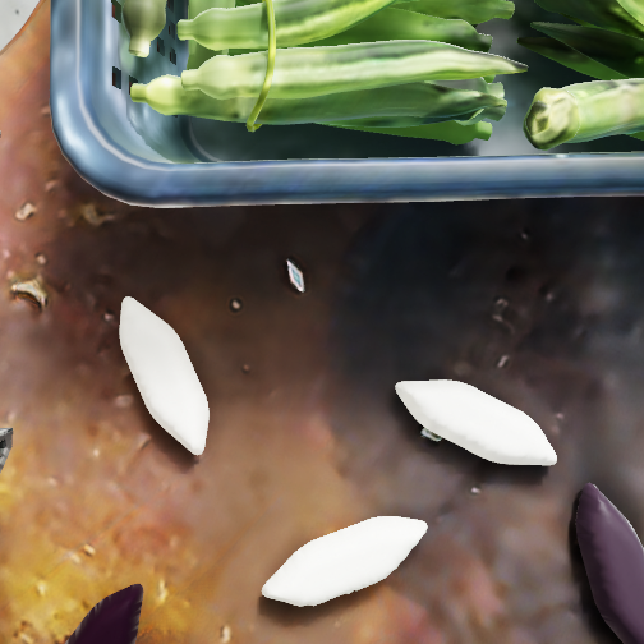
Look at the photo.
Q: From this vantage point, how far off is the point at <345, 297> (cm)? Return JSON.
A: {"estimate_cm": 34.4}
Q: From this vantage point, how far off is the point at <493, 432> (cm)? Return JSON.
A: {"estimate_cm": 32.8}
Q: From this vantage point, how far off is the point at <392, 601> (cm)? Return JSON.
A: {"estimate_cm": 33.9}
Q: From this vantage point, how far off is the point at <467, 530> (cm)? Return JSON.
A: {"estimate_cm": 34.3}
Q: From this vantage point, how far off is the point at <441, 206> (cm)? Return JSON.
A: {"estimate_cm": 34.8}
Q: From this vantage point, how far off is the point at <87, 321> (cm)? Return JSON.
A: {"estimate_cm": 33.5}
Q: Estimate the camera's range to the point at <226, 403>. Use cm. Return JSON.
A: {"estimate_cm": 33.8}
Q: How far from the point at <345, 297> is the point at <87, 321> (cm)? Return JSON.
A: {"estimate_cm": 11.9}
